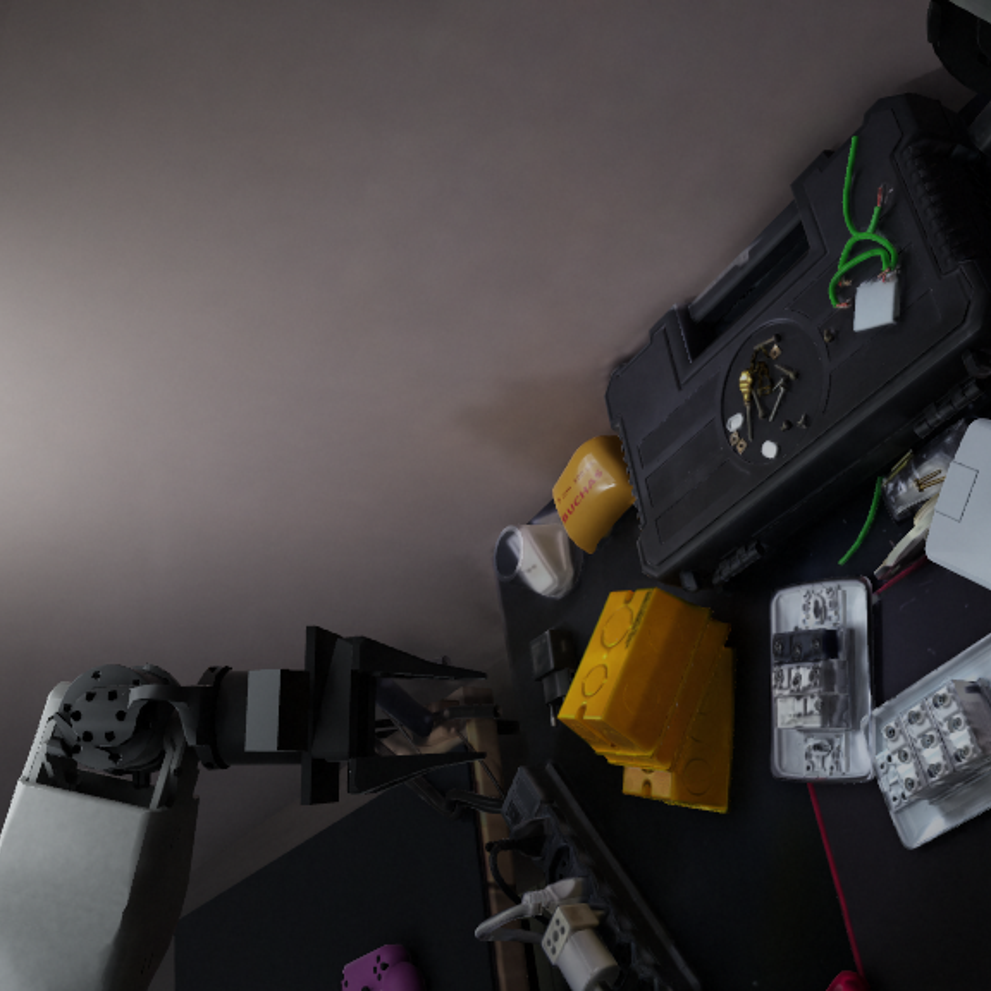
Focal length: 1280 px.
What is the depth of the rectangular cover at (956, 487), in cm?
66.5
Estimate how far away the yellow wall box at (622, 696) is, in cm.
88.2
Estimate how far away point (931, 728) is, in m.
0.676
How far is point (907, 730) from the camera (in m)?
0.691
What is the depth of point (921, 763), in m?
0.679
